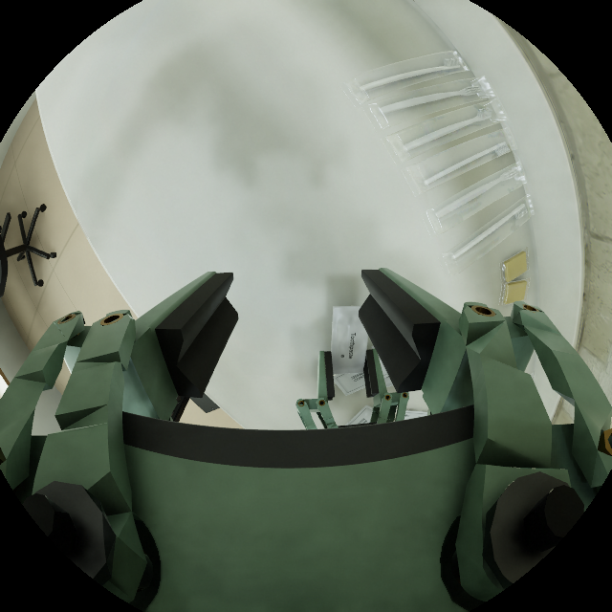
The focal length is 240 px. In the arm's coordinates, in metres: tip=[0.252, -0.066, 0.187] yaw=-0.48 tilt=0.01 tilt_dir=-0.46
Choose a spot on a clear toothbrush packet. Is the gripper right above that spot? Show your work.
Clear toothbrush packet: pixel (384, 79)
Spot straight below the gripper: (296, 242)
Offset right in the image: about 0.099 m
Offset up in the image: about 0.198 m
Image right, in the arm's axes = (cos(yaw), sin(yaw)) = (cos(-0.48), sin(-0.48)) = (0.887, -0.462)
Image up, in the arm's axes = (-sin(yaw), cos(yaw)) = (0.462, 0.887)
Move = offset right * image right + offset up * image up = 0.099 * (0.887, -0.462) + 0.198 * (0.462, 0.887) = (0.179, 0.130) m
New position = tip + move = (0.252, -0.066) + (0.179, 0.130) = (0.431, 0.064) m
Distance to move = sqrt(0.179^2 + 0.130^2) = 0.221 m
Lined up (within 0.02 m)? 0.221 >= 0.02, so no
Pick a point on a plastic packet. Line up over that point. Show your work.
Plastic packet: pixel (516, 293)
Spot straight below the gripper: (296, 242)
Offset right in the image: about 0.348 m
Offset up in the image: about -0.057 m
Image right, in the arm's axes = (cos(yaw), sin(yaw)) = (cos(-0.48), sin(-0.48)) = (0.887, -0.462)
Image up, in the arm's axes = (-sin(yaw), cos(yaw)) = (0.462, 0.887)
Move = offset right * image right + offset up * image up = 0.348 * (0.887, -0.462) + (-0.057) * (0.462, 0.887) = (0.282, -0.211) m
New position = tip + move = (0.252, -0.066) + (0.282, -0.211) = (0.534, -0.277) m
Distance to move = sqrt(0.282^2 + (-0.211)^2) = 0.352 m
Lined up already (within 0.02 m)? 0.352 >= 0.02, so no
